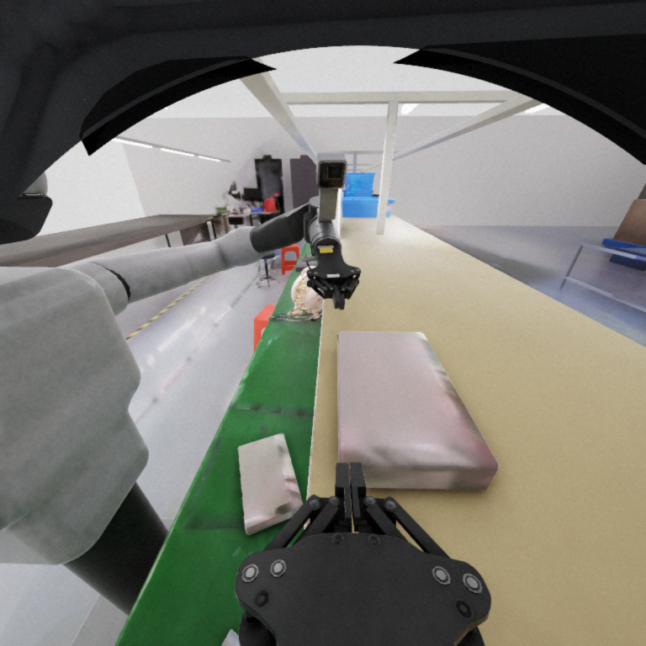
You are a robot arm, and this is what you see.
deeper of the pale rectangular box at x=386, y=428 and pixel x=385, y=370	pixel x=385, y=370
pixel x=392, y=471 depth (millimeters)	187
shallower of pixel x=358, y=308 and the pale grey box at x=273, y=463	pixel x=358, y=308
